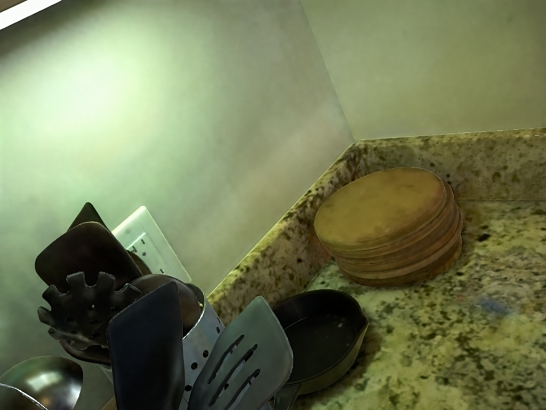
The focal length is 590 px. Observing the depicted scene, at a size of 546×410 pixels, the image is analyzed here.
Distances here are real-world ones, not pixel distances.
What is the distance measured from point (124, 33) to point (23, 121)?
15.3 cm

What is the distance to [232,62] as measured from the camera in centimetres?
75.6

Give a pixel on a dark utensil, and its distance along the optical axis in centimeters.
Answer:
(154, 331), 40.0 centimeters

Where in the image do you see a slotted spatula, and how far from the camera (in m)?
(270, 379), 0.348 m

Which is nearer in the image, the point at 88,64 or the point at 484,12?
the point at 88,64

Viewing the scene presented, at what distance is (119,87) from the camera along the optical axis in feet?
2.094

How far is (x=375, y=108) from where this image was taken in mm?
884

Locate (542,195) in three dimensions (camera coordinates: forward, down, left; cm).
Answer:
(77.7, -1.3, -35.4)

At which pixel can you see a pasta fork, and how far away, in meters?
[65,315], 0.444 meters

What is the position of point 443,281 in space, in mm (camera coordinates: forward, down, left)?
(728, 94, -210)

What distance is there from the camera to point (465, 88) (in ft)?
2.543

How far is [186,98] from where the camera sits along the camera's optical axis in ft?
2.309

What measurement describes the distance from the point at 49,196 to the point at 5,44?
149 millimetres

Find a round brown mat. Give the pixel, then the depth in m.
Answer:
[409, 266], 0.727 m

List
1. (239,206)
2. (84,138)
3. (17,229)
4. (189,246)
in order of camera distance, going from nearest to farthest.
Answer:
(17,229), (84,138), (189,246), (239,206)

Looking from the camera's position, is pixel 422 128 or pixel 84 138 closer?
pixel 84 138

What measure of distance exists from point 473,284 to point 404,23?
34.5 cm

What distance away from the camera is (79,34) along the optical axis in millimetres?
604

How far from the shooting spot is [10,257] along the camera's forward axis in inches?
21.90

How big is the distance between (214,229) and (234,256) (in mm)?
50

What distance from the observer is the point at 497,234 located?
30.06 inches
